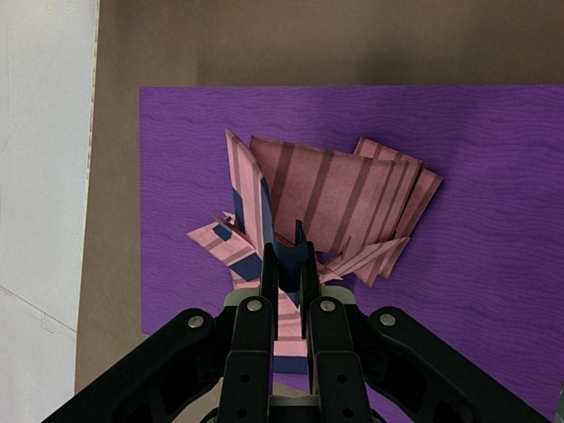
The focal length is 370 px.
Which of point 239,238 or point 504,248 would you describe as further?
point 504,248

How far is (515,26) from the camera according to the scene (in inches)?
15.44

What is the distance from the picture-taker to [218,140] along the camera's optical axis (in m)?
0.458

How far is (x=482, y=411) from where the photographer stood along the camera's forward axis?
9.1 cm

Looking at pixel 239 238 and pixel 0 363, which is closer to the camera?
pixel 239 238

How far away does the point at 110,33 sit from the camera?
636mm

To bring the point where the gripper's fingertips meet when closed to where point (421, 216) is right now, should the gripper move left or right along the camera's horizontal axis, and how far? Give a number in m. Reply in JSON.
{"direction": "right", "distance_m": 0.135}

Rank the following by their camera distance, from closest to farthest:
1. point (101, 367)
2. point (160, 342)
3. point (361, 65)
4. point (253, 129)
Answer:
point (160, 342) → point (253, 129) → point (361, 65) → point (101, 367)

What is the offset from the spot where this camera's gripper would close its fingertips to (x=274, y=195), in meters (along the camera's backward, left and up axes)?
(-0.073, 0.008, 0.031)

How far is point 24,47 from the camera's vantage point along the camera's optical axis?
2.429 feet

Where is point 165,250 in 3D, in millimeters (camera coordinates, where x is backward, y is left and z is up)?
(-522, 164, -55)

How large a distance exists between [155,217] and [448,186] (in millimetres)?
378

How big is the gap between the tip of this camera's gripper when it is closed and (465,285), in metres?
0.265

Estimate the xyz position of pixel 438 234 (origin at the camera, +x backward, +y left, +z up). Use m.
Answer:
(-0.363, -0.153, -0.023)

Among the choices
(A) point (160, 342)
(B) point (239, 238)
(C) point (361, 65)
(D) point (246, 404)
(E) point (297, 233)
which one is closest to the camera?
(D) point (246, 404)

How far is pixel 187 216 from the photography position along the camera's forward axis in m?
0.496

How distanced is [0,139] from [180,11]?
1.794 ft

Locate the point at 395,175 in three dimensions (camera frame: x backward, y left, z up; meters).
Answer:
(-0.274, -0.084, 0.026)

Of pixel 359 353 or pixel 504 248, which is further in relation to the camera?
pixel 504 248

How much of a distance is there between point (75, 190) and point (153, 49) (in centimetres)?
32.6

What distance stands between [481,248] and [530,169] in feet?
0.265

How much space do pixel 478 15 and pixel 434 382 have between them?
1.426 ft

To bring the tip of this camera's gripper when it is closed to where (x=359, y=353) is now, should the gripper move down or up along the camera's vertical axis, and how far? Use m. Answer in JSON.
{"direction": "down", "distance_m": 0.024}

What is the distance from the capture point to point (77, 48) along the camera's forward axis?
2.222 feet

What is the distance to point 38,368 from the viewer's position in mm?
884

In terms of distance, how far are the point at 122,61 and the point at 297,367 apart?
0.561m

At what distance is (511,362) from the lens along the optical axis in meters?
0.352
